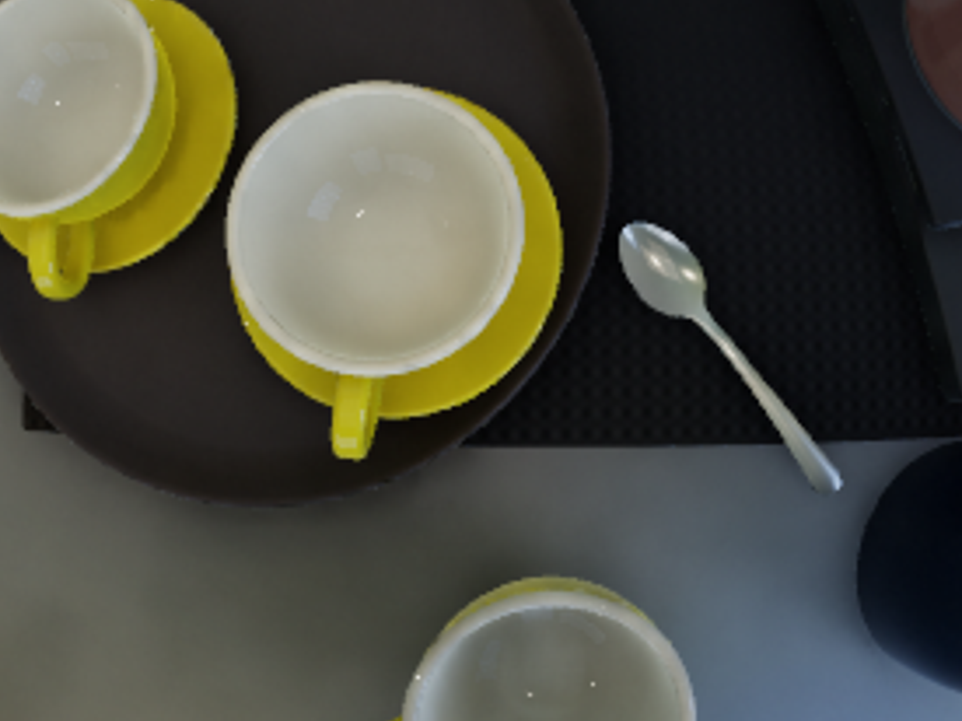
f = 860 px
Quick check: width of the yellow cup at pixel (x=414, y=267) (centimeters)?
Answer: The width across the yellow cup at pixel (x=414, y=267) works out to 9.3 cm.
